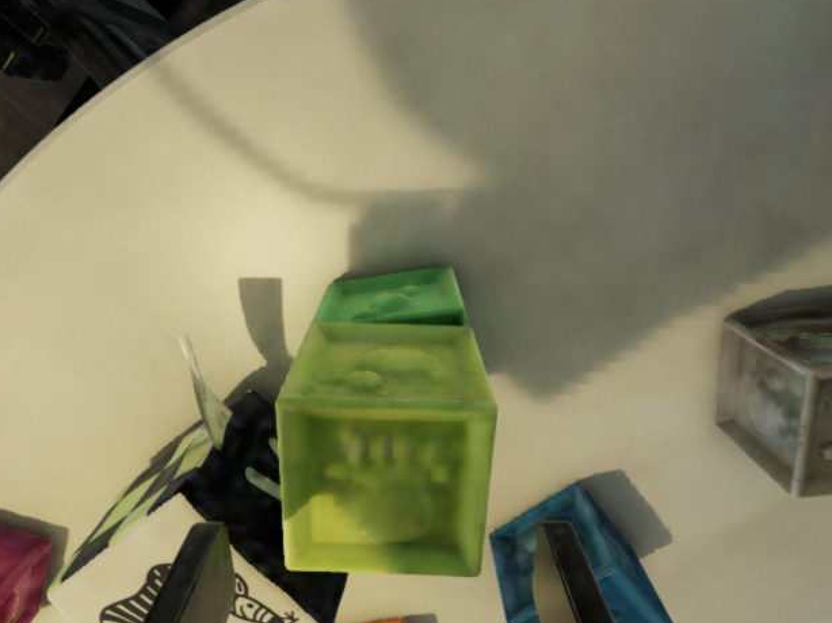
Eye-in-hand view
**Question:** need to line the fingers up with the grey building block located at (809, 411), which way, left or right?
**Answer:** Right

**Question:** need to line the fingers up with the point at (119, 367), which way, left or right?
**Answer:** Left

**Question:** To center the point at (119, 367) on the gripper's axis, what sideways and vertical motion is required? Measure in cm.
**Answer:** 12.4 cm to the left, 1.5 cm down

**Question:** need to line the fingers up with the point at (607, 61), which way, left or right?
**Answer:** Right

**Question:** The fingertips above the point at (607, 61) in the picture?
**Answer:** No

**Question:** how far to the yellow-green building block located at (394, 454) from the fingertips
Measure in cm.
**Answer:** 1.9 cm

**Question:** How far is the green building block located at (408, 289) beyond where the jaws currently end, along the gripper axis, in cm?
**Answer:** 10.2 cm

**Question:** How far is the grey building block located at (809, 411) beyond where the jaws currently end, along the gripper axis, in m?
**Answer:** 0.064 m

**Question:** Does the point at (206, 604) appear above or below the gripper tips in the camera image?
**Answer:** Below

